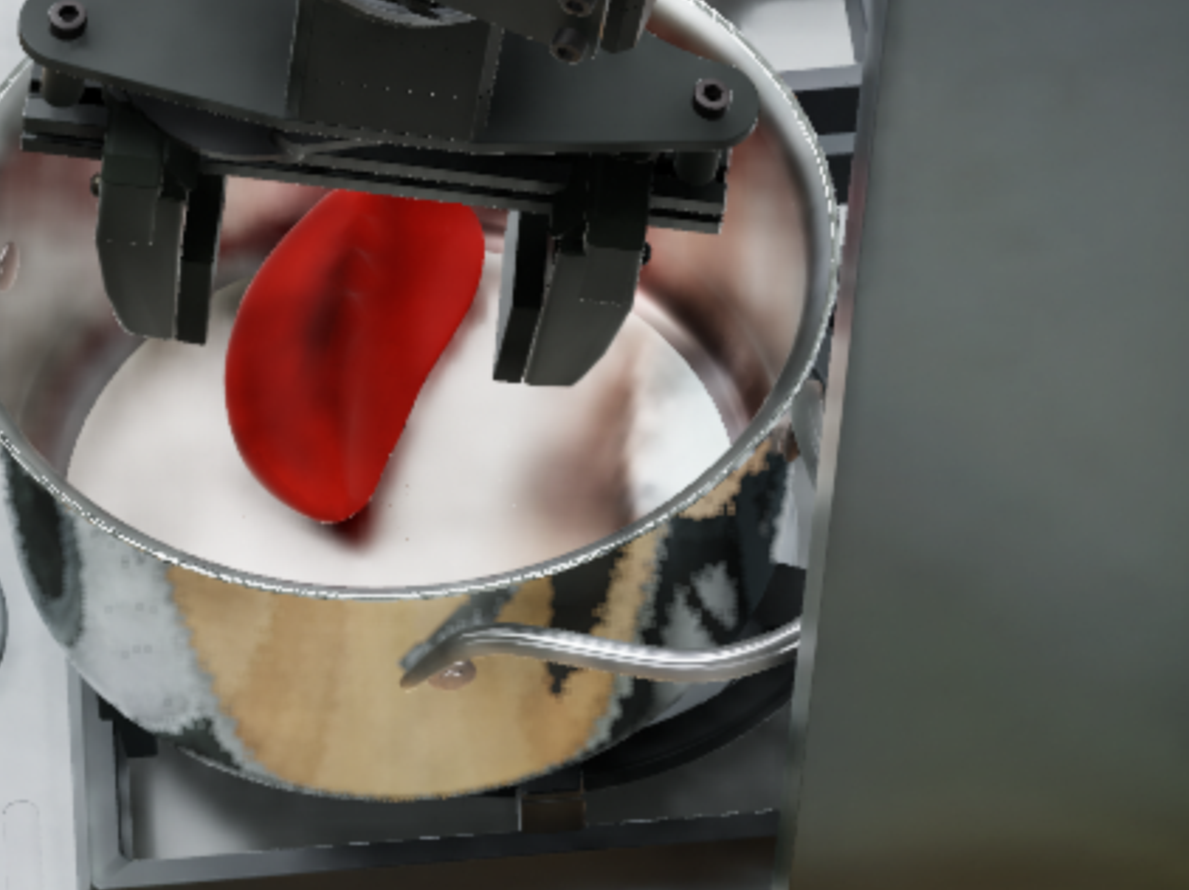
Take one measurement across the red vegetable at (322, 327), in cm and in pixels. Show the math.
Actual span ≈ 3.0 cm
Edges: (248, 289), (424, 381)
Span in pixels = √((424 - 248)² + (381 - 289)²) = 199 px
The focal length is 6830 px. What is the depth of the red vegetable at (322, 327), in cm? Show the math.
Depth = focal length × actual span / span in pixels = 6830 × 3.0 / 199 = 103.0 cm
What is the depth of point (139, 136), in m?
0.951
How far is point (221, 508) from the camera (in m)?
1.014
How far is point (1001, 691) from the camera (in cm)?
91.3
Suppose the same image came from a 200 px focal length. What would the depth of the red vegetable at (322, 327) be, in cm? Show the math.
Depth = focal length × actual span / span in pixels = 200 × 3.0 / 199 = 3.0 cm
